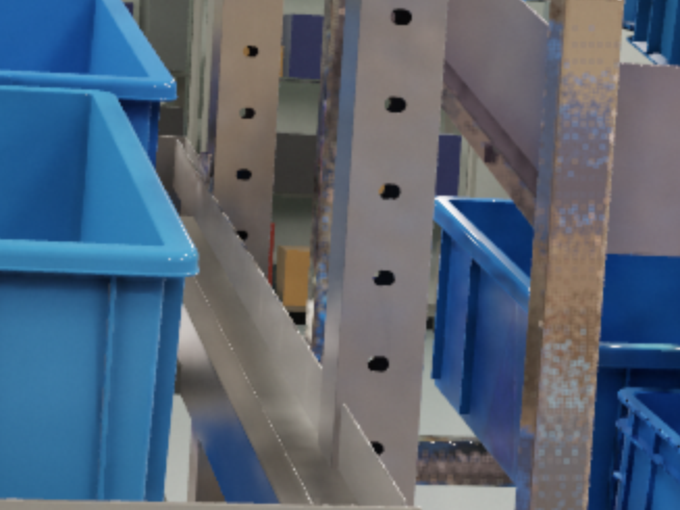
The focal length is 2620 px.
What distance separates point [19, 277] from the camera (centimeters)? Roughly is fine. Format: JSON
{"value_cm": 135}
Point [80, 215] closer than point [502, 450]? Format: JSON
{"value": true}
i need the depth for point [11, 121]
(Unit: centimeters) Roughly is fine. Format: JSON
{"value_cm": 178}
Roughly how far is point [19, 277] from point [11, 121] in the actual scene (centimeters)? Roughly is fine. Format: JSON
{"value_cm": 44}
What's the distance to point [518, 309] from the camera position (centimeters)? Roughly is fine. Format: JSON
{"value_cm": 212}
which is nearer, point [88, 90] or point [28, 417]
Format: JSON
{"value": "point [28, 417]"}
